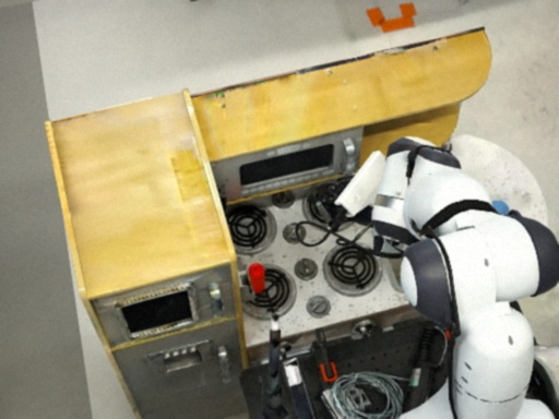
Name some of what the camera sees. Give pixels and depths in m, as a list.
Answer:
- microwave (262,170): 2.034 m

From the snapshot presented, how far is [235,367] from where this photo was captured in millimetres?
2282

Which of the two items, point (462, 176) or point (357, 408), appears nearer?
point (462, 176)

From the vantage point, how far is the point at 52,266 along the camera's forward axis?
2.905 m

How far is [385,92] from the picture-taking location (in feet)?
6.552

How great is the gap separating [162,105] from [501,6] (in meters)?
1.758

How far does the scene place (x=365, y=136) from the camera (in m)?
2.155

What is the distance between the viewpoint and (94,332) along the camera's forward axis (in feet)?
9.211

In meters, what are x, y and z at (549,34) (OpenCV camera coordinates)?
(0.883, -0.573, 3.292)

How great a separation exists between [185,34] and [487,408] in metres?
2.184

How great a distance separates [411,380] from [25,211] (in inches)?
58.21

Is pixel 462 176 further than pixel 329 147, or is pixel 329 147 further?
pixel 329 147

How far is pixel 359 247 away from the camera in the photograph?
1.771 m

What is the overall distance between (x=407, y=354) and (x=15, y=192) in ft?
4.898

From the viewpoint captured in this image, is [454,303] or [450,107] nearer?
[454,303]

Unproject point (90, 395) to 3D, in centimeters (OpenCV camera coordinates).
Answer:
(-51.1, 50.3, 272.0)

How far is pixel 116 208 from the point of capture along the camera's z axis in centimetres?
185.2

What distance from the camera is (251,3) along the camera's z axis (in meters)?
3.362
